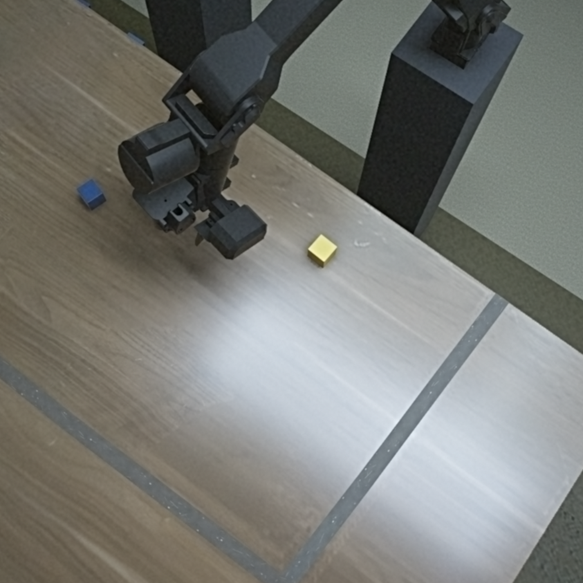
Q: Say the depth of the blue cube located at (95, 200). Measure in centimetres.
A: The z-distance from the camera to the blue cube located at (95, 200) is 105.2 centimetres.
Q: i need the depth for the surface at (252, 151)
Measure in centimetres.
A: Looking through the camera, the surface at (252, 151) is about 110.0 centimetres away.
Q: How far from the camera would you say the surface at (76, 112) is? Measure in centimetres.
A: The estimated depth of the surface at (76, 112) from the camera is 111.1 centimetres.
Q: Is the yellow block located at (322, 245) more distant from the camera than 200 centimetres? Return a boolean.
A: false
Q: Does the surface at (419, 72) sit beyond the 210 centimetres mark from the camera? Return a boolean.
A: false
Q: At what distance from the camera does the surface at (579, 418) appear? Measure in centimetres.
A: Looking through the camera, the surface at (579, 418) is about 100.2 centimetres away.
